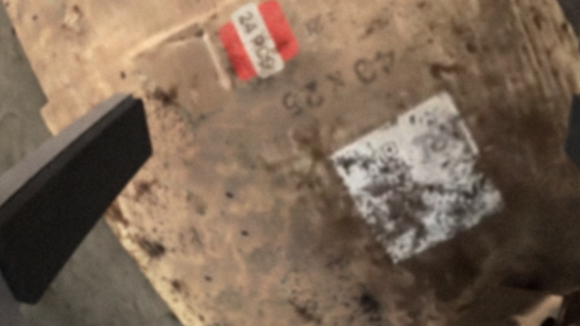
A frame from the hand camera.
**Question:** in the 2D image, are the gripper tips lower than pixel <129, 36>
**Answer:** Yes.

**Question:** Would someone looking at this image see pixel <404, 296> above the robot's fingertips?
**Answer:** No.

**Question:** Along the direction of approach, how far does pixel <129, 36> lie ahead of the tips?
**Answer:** 21.6 cm.

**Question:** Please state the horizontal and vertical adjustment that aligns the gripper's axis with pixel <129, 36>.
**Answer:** 16.3 cm left, 2.8 cm down.

